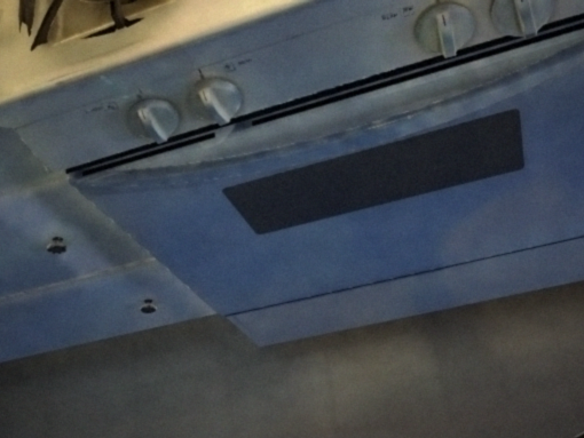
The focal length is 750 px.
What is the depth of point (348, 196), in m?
1.041
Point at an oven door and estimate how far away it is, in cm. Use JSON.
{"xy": [483, 140], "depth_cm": 94.5}
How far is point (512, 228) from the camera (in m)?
1.162
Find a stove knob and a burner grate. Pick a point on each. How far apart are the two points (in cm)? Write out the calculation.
Stove knob: pixel (140, 119), depth: about 83.4 cm
Burner grate: pixel (115, 12), depth: about 80.2 cm
Gap in the image plane: about 11.1 cm
Depth gap = 83.4 - 80.2 = 3.2 cm
Straight-line distance = sqrt(gap in the image plane^2 + depth gap^2) = sqrt(11.1^2 + 3.2^2) = 11.6 cm
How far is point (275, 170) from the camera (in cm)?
97.2
